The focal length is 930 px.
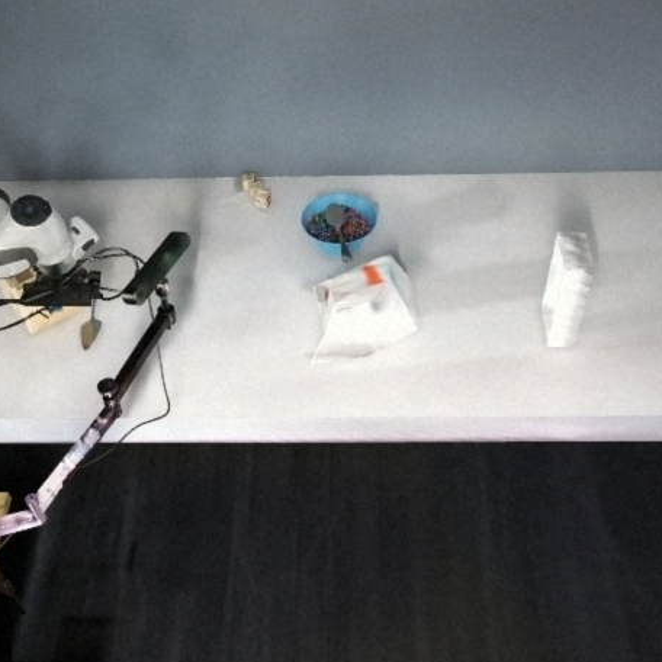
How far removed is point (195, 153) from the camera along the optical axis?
2321 millimetres

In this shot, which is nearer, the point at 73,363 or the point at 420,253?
the point at 73,363

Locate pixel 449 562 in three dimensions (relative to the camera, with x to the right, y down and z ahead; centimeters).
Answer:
(36.0, 70.5, 279.8)

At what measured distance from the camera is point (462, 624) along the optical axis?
8.736ft

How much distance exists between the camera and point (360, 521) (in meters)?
2.901

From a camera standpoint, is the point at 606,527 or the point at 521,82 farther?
the point at 606,527

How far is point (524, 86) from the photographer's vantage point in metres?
2.173

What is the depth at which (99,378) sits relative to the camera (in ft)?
6.389

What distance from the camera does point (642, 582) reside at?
2738mm

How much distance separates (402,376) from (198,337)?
45.4 cm

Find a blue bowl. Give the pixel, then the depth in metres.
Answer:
(366, 212), 2.203 metres

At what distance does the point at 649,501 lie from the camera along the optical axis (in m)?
2.925

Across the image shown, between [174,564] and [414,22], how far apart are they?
1712mm

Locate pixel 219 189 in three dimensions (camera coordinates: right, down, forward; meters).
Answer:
(-0.279, -0.354, 2.349)

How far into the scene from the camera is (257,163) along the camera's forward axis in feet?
7.686

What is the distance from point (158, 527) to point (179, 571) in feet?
0.567

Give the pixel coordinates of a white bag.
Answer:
(349, 317)

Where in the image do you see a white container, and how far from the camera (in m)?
[556, 320], 1.907 m

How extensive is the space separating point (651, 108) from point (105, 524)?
198.4 cm

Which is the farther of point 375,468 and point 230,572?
point 375,468
